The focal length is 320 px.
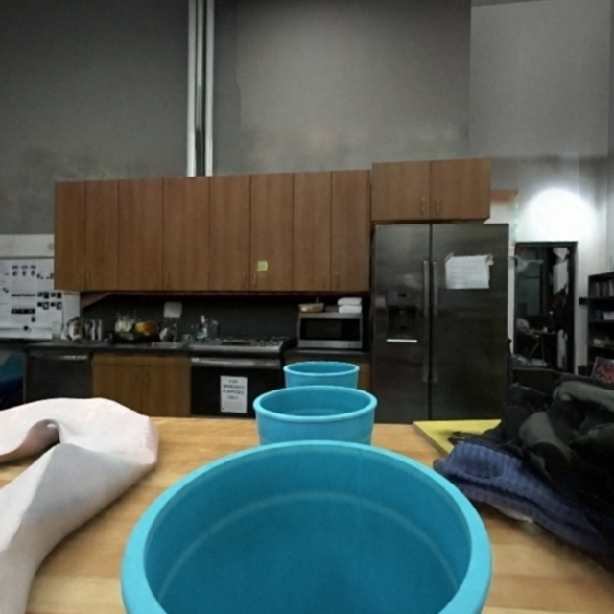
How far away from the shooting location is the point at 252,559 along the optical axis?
0.098 metres

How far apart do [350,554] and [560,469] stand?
0.214m

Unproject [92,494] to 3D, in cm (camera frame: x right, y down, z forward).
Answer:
(-17.0, 15.4, 26.0)

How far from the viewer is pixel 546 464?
0.729 ft

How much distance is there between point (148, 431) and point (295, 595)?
1.111 ft

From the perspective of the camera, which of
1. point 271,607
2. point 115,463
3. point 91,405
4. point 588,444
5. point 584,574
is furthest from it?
point 91,405

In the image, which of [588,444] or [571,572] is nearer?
[571,572]

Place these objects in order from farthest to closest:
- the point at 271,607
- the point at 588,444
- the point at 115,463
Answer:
1. the point at 115,463
2. the point at 588,444
3. the point at 271,607

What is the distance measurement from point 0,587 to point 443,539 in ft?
0.749

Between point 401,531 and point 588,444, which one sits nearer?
point 401,531

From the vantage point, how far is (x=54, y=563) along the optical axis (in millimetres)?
223

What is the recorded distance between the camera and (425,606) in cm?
8.0

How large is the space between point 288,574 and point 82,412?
0.462 m

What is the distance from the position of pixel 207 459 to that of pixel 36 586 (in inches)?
7.07

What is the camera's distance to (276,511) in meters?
0.103

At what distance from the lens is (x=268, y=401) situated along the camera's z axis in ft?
0.686

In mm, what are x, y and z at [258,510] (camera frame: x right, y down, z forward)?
(-15, 67, 100)

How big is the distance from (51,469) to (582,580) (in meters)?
0.366

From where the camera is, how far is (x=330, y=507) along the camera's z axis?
0.341 feet

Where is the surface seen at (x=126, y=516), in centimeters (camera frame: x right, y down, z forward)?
(-15.1, 18.1, 27.2)

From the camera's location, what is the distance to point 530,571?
0.193m

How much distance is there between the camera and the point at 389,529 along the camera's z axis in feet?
0.306

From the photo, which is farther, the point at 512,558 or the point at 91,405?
the point at 91,405
